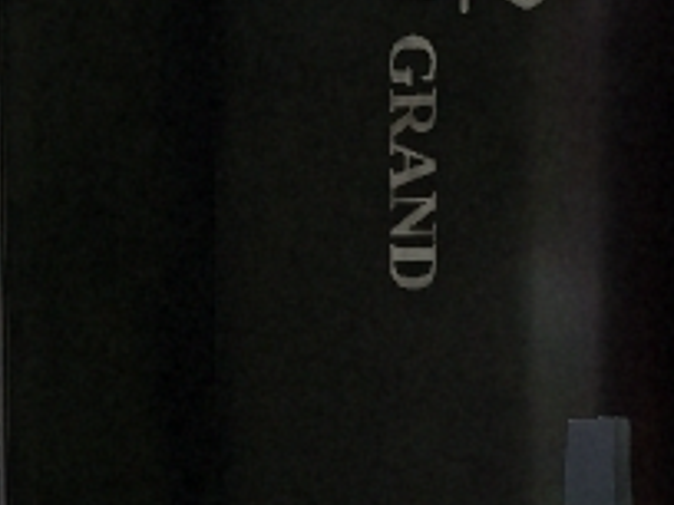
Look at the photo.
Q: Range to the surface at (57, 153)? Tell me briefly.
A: It's 26.7 cm away.
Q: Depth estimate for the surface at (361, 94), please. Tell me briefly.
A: That's 27.1 cm.
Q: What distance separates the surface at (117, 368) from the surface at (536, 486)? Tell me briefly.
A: Looks like 7.9 cm.
